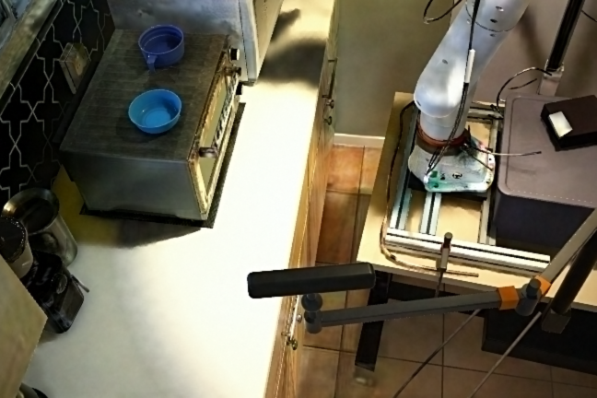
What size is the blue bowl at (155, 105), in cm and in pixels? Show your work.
True size ≈ 11.3 cm
Edges: (128, 111), (180, 111)
Apparent size = 180 - 128 = 52 px
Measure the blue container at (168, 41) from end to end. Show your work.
True size ≈ 10.7 cm
Edges: (143, 54), (183, 37)
Apparent size = √((183 - 143)² + (54 - 37)²) = 43 px
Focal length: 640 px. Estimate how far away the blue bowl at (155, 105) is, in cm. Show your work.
Distance from the camera = focal length · true size / apparent size = 640 · 11.3 / 52 = 139.1 cm
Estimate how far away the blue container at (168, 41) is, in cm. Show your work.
Distance from the camera = focal length · true size / apparent size = 640 · 10.7 / 43 = 159.3 cm
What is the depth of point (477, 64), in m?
1.361
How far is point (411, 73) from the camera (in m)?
2.519
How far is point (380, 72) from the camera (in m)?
2.545
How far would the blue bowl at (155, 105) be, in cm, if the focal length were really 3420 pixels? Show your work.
Distance from the camera = focal length · true size / apparent size = 3420 · 11.3 / 52 = 743.2 cm
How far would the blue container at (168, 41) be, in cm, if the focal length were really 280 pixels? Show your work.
Distance from the camera = focal length · true size / apparent size = 280 · 10.7 / 43 = 69.7 cm
